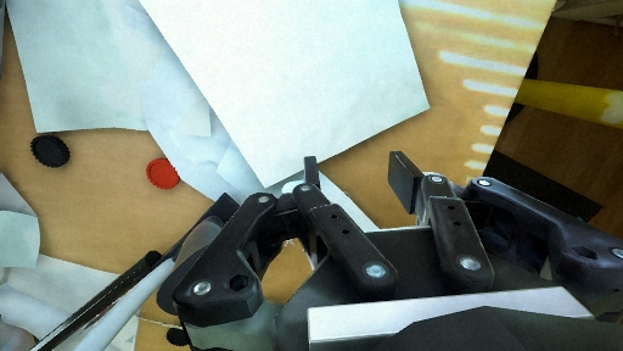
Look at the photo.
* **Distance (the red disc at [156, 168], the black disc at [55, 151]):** 95 mm
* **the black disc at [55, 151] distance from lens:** 268 mm
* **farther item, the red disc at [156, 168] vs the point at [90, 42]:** the red disc at [156, 168]
